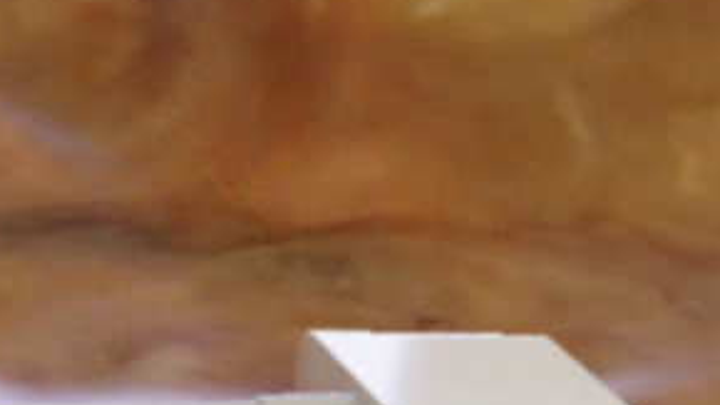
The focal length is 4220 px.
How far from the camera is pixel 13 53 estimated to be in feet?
1.640

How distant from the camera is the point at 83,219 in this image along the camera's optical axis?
18.56 inches

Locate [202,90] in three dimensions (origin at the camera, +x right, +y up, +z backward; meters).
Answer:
(-0.018, 0.013, -0.483)

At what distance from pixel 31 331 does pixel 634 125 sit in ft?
0.263

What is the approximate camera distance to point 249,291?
0.464 m

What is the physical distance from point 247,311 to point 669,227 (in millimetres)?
51

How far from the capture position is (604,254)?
47.3 cm

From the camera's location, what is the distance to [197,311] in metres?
0.460

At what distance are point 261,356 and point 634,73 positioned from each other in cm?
6.6

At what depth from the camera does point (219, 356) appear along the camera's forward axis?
1.479ft

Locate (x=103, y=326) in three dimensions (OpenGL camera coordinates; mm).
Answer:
(-28, -13, -453)

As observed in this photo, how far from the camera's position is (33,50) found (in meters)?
0.500

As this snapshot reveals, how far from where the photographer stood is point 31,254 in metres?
0.464

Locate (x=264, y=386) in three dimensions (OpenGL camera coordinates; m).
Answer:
(-0.010, -0.019, -0.447)

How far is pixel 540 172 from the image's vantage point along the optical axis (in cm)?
48.2
